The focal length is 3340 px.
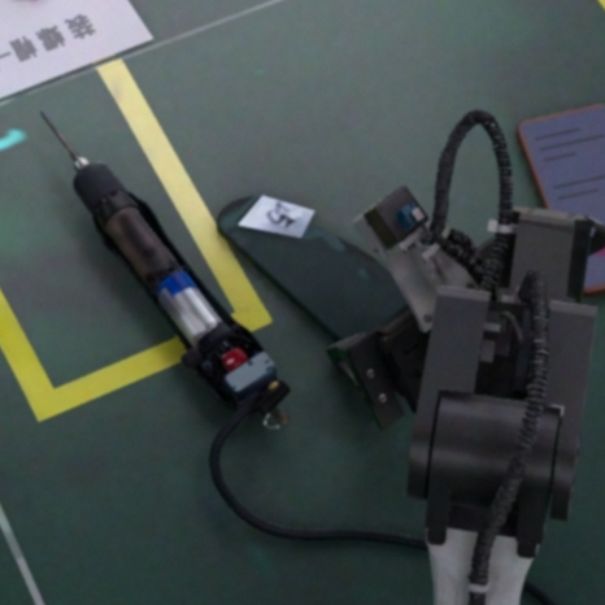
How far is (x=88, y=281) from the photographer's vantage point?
7.767 ft

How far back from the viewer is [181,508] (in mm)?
2262

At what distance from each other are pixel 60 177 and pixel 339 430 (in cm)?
29.6

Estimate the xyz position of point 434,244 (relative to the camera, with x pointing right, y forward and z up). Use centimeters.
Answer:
(8.6, 218.9, 3.8)

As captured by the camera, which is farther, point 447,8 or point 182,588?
point 447,8

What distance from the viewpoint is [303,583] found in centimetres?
222.8

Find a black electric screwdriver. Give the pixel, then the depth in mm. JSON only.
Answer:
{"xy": [196, 312], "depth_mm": 2300}

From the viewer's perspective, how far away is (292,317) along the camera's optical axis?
7.702ft

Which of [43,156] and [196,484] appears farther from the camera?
[43,156]

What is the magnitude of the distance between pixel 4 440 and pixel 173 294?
15.4 centimetres

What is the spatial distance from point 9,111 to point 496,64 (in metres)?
0.36

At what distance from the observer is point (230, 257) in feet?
7.80

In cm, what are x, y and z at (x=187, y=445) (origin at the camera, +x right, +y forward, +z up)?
(-7.9, 228.9, -9.8)

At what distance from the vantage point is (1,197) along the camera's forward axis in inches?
94.85

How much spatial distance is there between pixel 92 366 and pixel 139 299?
0.07 m

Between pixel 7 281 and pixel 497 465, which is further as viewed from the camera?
pixel 7 281

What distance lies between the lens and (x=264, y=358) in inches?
89.58

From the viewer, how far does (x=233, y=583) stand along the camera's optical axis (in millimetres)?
2228
